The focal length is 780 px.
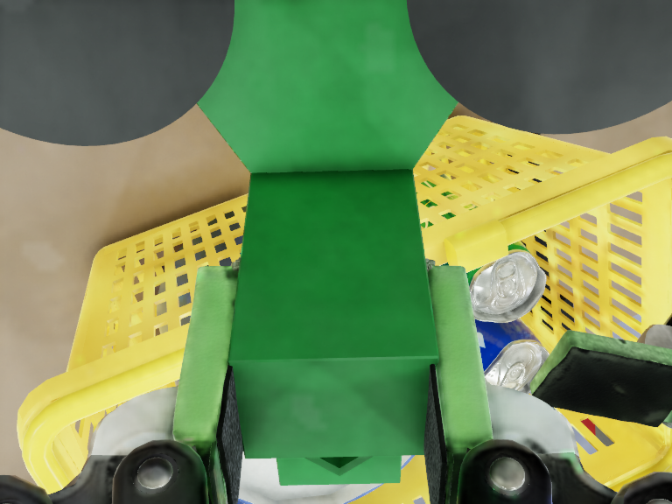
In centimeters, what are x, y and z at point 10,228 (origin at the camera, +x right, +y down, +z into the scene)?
(-20.1, -1.4, 48.2)

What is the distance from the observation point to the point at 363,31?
0.134 m

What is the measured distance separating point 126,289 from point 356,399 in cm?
33.6

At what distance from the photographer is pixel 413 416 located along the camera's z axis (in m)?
0.127

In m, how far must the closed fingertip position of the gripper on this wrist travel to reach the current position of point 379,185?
0.025

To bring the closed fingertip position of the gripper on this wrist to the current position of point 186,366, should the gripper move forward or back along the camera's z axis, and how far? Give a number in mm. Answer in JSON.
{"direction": "back", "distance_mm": 27}

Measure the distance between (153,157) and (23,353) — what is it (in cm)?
16.3

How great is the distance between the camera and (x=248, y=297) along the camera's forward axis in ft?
0.420

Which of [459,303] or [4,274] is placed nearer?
[459,303]

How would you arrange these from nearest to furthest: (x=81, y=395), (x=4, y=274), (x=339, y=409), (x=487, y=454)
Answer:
(x=487, y=454) < (x=339, y=409) < (x=81, y=395) < (x=4, y=274)

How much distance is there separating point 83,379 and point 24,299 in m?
0.197

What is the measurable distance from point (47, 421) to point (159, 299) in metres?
0.102

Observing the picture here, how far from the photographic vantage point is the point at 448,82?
0.094m

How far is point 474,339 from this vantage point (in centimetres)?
12.2

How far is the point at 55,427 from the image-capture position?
0.331 metres

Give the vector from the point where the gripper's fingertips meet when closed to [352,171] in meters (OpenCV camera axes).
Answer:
(0.003, -0.026, 0.009)

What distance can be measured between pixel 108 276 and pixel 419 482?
25.1cm

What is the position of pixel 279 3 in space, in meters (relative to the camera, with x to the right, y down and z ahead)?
(-0.009, -0.041, 0.130)

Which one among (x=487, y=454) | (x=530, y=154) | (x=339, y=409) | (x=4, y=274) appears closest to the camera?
(x=487, y=454)

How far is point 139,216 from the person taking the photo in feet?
1.666

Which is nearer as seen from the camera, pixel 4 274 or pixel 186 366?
pixel 186 366

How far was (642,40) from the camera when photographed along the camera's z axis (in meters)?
0.091

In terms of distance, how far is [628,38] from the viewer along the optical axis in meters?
0.091

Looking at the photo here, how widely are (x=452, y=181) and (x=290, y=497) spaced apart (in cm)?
21.9

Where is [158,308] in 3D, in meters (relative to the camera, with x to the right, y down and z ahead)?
(-0.121, 0.038, 0.532)

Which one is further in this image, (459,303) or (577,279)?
(577,279)

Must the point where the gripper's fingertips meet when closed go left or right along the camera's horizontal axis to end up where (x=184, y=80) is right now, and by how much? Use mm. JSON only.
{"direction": "left", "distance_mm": 18}
